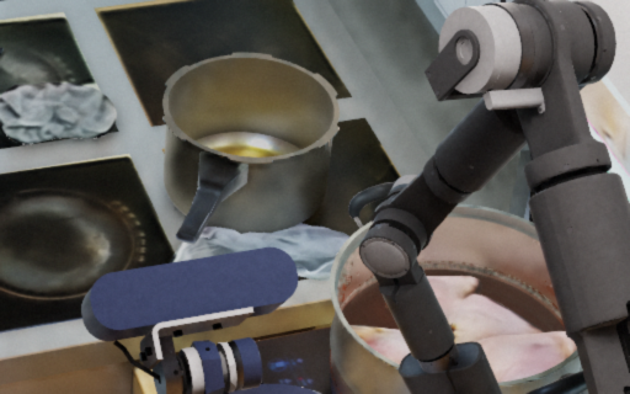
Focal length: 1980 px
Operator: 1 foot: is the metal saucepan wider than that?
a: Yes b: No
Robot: b
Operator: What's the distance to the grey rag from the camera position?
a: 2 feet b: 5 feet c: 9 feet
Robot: c
